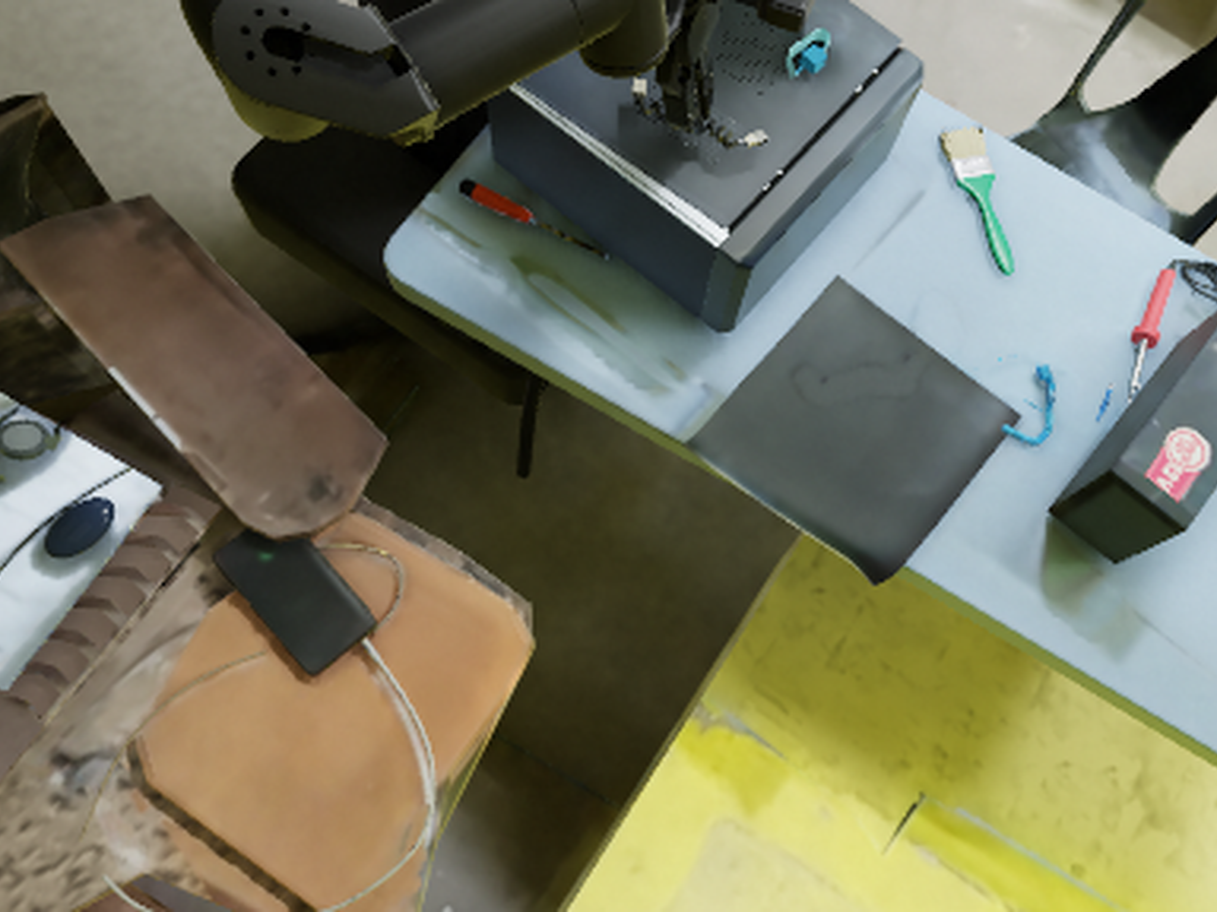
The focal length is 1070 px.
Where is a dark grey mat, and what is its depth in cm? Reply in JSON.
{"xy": [911, 425], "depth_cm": 123.6}
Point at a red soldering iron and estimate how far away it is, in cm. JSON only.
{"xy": [1142, 340], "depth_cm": 129.8}
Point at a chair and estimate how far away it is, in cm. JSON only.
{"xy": [1148, 125], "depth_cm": 159.8}
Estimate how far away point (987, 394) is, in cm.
126.2
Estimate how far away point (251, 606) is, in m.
1.057
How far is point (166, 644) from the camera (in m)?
1.067
